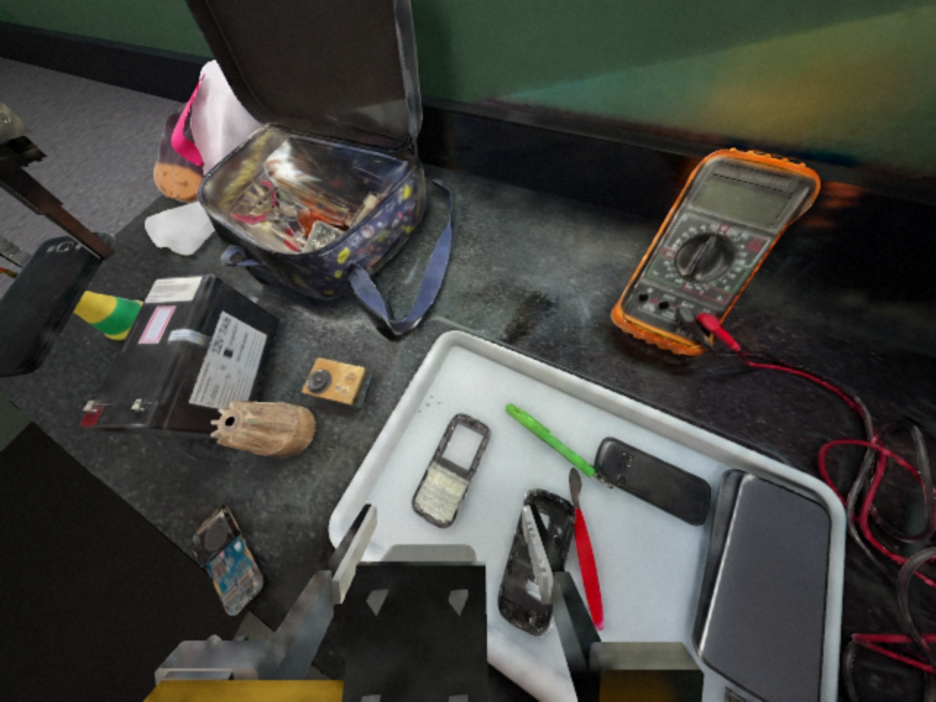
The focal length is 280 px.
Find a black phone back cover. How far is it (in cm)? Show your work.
Position in the image: (677, 495)
Endpoints: (643, 501), (663, 460)
Size in the image = √((663 - 643)² + (501 - 460)²) = 46 px
Physical size ≈ 4.2 cm
Depth = focal length × physical size / size in the image = 280 × 4.2 / 46 = 25.6 cm
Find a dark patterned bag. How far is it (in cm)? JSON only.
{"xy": [372, 97], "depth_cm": 33.0}
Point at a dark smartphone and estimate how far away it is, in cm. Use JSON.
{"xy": [750, 632], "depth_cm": 19.8}
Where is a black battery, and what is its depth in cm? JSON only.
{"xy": [201, 338], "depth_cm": 26.6}
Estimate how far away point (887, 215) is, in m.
0.270
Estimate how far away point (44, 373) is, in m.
0.372
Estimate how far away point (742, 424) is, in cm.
27.1
